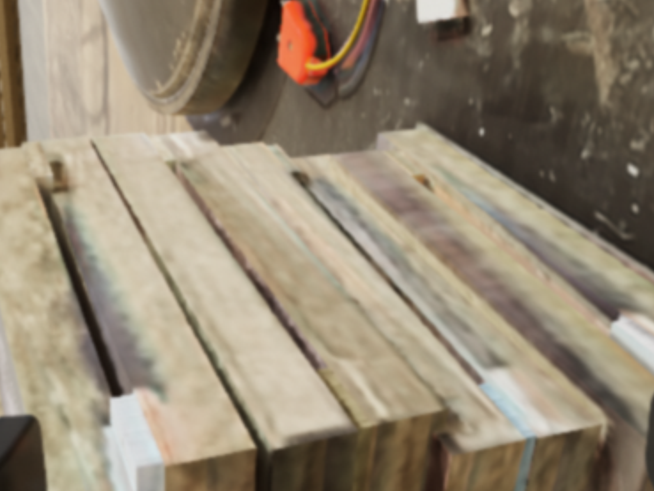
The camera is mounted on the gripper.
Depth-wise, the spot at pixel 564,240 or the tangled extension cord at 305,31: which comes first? the spot at pixel 564,240
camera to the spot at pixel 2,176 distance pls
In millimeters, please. 317 mm
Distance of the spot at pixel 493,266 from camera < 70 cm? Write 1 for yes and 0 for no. 1
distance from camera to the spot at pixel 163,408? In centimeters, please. 22 cm
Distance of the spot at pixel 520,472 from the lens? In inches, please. 10 in
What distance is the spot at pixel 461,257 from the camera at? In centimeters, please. 32 cm
